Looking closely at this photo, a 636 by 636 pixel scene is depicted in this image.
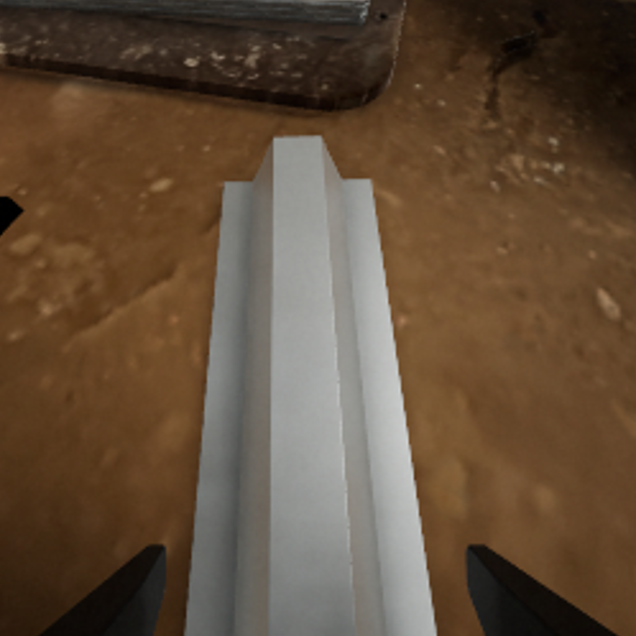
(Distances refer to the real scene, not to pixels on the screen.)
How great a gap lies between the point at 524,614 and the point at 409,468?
0.073 m

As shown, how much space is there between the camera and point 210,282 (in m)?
0.180

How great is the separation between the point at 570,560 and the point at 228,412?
12.4 cm

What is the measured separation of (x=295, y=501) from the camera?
12.7cm

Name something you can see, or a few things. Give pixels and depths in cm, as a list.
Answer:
- silver metal strip [279, 530]: 12.5 cm

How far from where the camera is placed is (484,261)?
191 millimetres

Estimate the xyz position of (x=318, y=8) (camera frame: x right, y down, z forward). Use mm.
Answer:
(-2, -202, 214)

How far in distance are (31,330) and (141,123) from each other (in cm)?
12.6

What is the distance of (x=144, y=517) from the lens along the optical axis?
0.155 m

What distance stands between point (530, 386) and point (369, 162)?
4.99 inches

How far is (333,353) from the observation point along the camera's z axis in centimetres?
13.9

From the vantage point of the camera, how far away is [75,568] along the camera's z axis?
14.9 cm

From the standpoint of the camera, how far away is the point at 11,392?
162 mm

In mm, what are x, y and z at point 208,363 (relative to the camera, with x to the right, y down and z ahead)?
(-48, 13, 170)

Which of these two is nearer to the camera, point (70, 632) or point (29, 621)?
point (70, 632)

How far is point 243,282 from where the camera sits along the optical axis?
0.586ft
